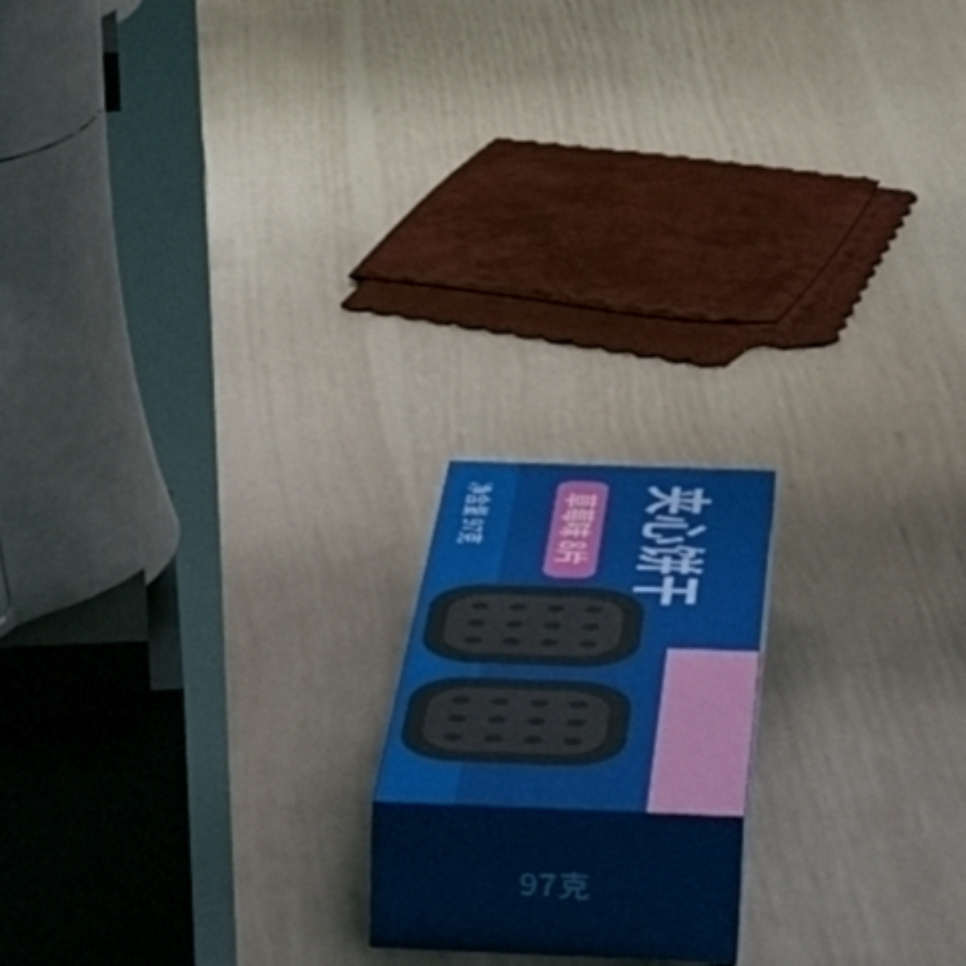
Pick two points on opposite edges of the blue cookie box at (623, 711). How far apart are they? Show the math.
Real size ≈ 9.8 cm
Opposite edges: (395, 700), (759, 718)
Apparent size = sqrt((759 - 395)^2 + (718 - 700)^2) = 364 px
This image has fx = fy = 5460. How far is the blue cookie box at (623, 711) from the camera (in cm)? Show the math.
Depth = focal length * real size / apparent size = 5460 * 9.8 / 364 = 147.0 cm
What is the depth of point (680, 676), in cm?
147.3
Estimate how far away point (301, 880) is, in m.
1.467
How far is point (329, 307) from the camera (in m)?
1.842
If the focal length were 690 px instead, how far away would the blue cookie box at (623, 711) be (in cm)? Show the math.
Depth = focal length * real size / apparent size = 690 * 9.8 / 364 = 18.6 cm
